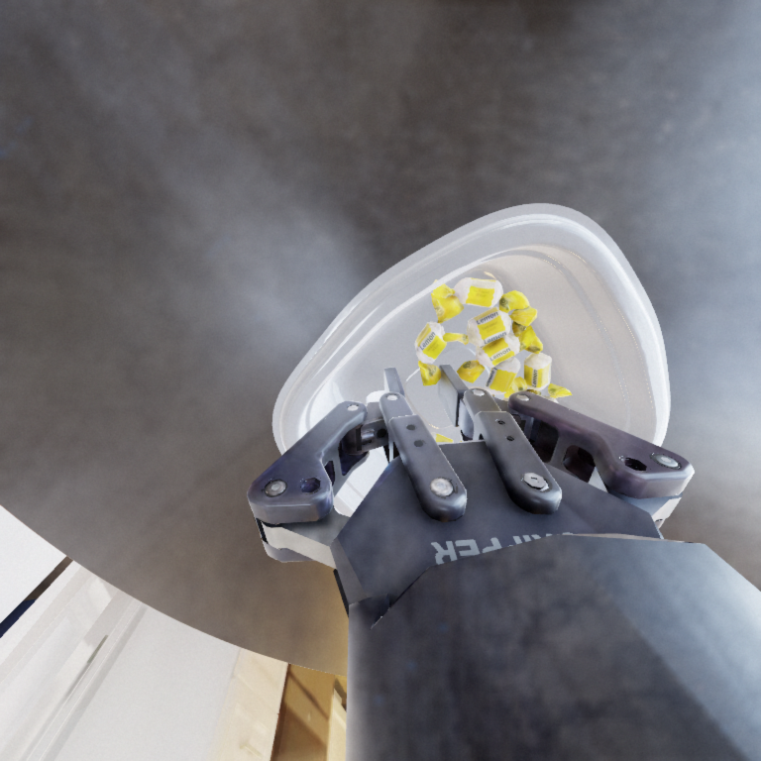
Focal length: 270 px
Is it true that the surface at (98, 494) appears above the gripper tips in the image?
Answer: No
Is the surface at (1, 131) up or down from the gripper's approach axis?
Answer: Up
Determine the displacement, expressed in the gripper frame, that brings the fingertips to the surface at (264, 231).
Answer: Left: 3.2 in / up: 3.2 in / forward: 0.3 in
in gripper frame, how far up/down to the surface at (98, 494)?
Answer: Down: 3.8 in
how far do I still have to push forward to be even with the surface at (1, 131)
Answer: 0.4 in
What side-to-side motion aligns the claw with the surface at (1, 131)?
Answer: Left: 7.3 in
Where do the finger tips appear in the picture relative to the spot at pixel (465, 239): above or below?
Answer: Below
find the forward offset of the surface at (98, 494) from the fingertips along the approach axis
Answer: 0.5 in
